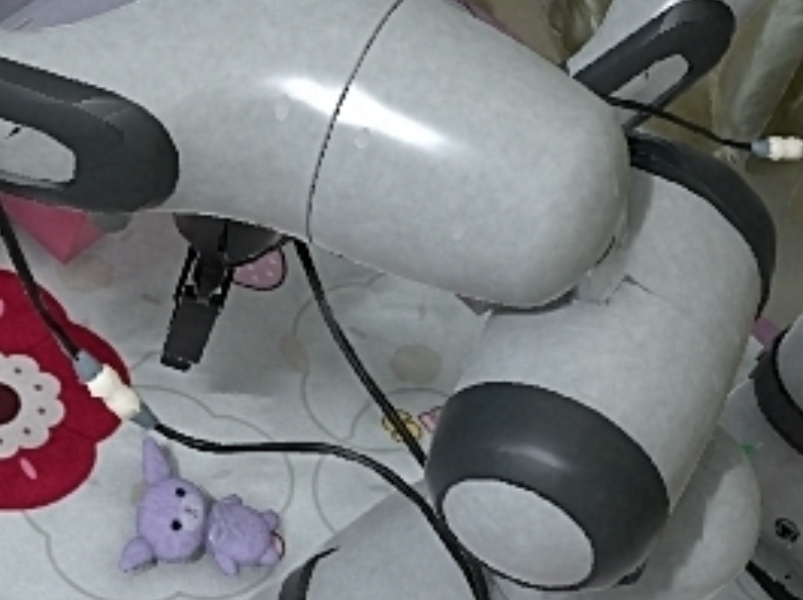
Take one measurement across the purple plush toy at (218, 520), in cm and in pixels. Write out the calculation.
Actual span ≈ 10.3 cm
Endpoints: (139, 504), (272, 531)
Span in the image = sqrt((272 - 139)^2 + (531 - 504)^2) = 136 px
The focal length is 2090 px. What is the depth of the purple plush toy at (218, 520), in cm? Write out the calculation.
Distance from the camera = focal length * actual span / span in the image = 2090 * 10.3 / 136 = 158.3 cm
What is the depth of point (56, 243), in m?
1.651
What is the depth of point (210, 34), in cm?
79.8
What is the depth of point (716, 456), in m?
0.958
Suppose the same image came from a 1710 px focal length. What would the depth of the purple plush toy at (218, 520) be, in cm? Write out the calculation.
Distance from the camera = focal length * actual span / span in the image = 1710 * 10.3 / 136 = 129.5 cm
